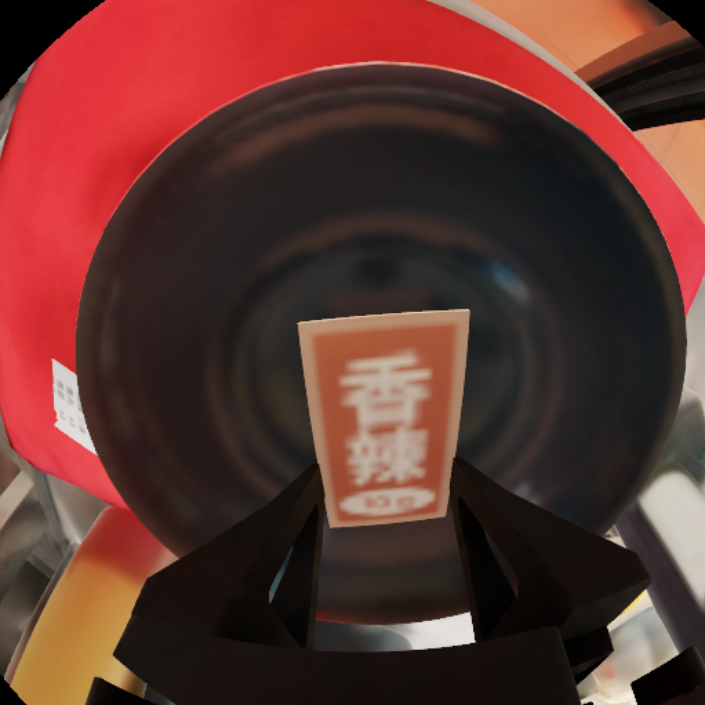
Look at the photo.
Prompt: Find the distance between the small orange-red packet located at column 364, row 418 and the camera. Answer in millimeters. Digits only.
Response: 100

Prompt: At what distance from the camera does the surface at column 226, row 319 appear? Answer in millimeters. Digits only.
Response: 122

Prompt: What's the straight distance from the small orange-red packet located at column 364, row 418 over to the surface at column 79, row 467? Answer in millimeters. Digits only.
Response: 223

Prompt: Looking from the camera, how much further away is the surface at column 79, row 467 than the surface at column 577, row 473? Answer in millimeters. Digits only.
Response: 63

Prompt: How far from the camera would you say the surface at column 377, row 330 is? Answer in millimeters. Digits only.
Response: 90

